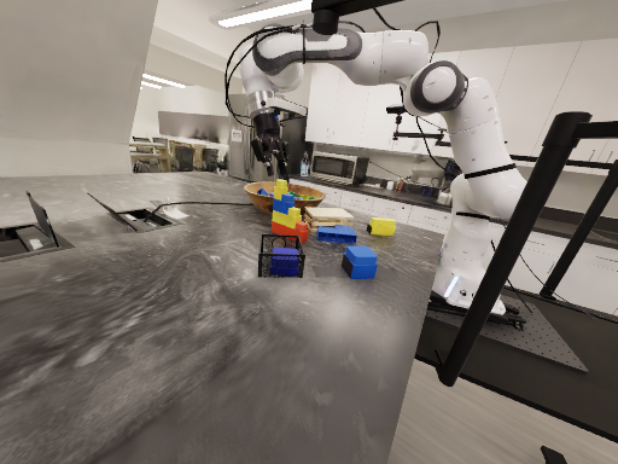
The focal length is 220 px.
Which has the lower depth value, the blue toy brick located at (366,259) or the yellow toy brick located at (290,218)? The blue toy brick
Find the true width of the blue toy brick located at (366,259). 8.4 cm
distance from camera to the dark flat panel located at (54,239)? 50.4 cm
